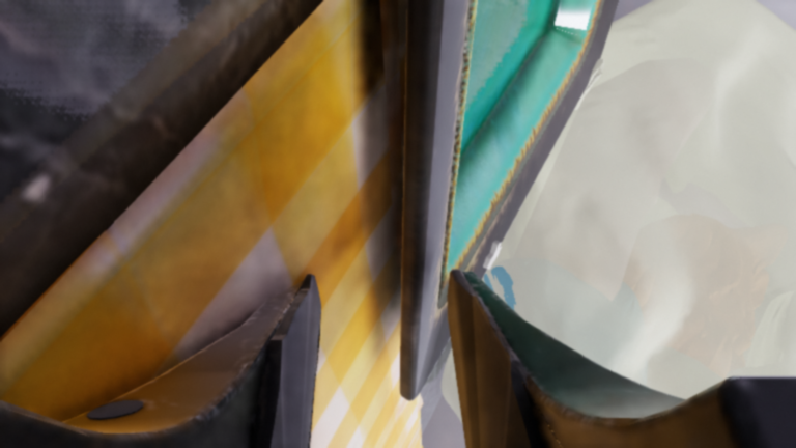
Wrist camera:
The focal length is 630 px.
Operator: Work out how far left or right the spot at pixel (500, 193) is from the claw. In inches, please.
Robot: It's 1.7 in to the right.
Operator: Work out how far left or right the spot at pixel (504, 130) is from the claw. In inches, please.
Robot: It's 1.8 in to the right.
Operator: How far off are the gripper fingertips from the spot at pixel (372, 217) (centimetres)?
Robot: I'd put it at 2.3 cm.
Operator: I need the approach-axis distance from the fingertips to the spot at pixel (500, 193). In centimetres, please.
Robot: 7.2 cm from the fingertips.
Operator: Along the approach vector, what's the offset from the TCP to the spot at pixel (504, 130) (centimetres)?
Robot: Still 9.5 cm.
